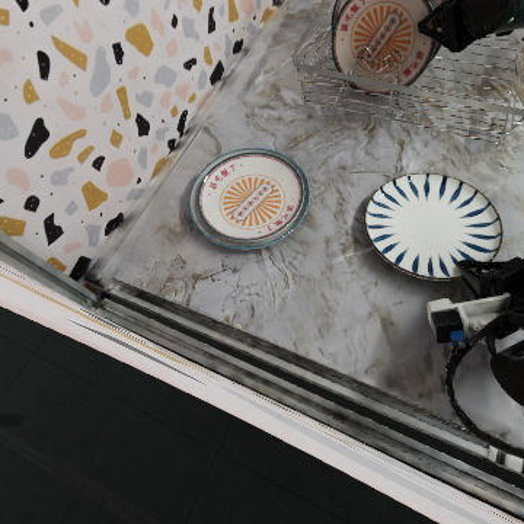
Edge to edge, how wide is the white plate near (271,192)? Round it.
That'd be about 18 centimeters.
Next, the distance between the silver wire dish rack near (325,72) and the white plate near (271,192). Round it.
Best guess: 22 centimeters.
